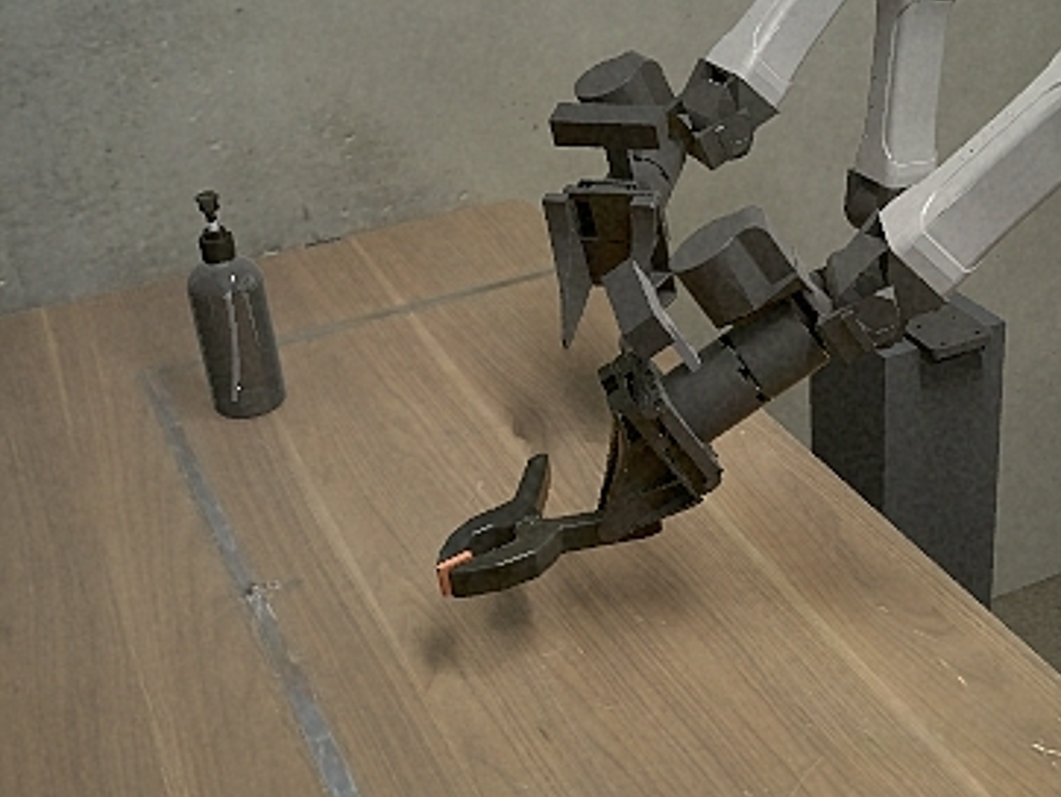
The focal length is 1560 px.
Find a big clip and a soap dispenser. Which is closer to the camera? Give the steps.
Big clip: pixel (517, 528), depth: about 109.5 cm
Soap dispenser: pixel (262, 388), depth: about 142.6 cm
Depths: 109.5 < 142.6
Answer: big clip
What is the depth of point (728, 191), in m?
2.003
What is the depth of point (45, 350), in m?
1.590
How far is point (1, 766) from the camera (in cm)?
104.2
